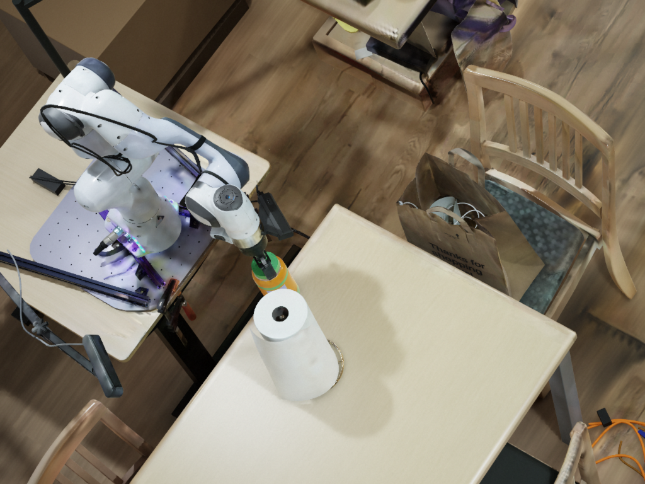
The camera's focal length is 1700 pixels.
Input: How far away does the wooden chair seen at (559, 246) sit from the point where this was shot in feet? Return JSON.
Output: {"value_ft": 15.4}
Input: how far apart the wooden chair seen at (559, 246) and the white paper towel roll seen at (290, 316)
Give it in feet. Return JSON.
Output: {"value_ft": 3.1}
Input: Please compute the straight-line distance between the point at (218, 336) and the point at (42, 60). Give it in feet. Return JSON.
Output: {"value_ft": 3.8}
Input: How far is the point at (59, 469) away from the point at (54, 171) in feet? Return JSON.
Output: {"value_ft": 3.1}
